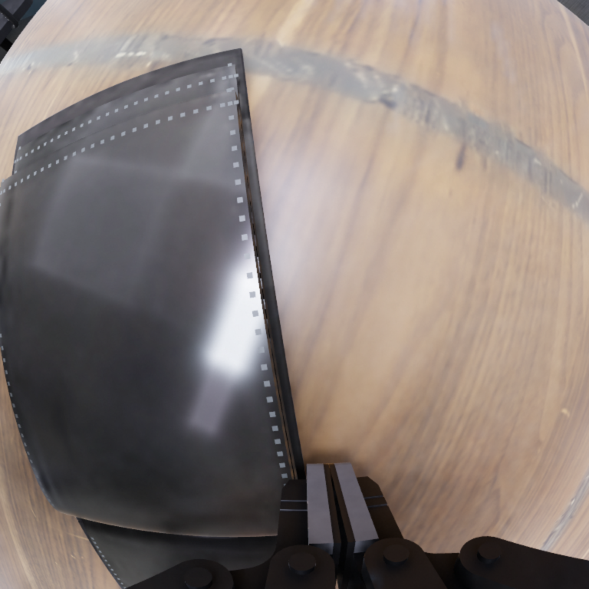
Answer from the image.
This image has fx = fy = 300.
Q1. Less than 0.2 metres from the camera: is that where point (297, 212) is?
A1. Yes.

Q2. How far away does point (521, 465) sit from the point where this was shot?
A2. That's 0.098 metres.

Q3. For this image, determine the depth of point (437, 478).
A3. Point (437, 478) sits about 0.098 metres away.

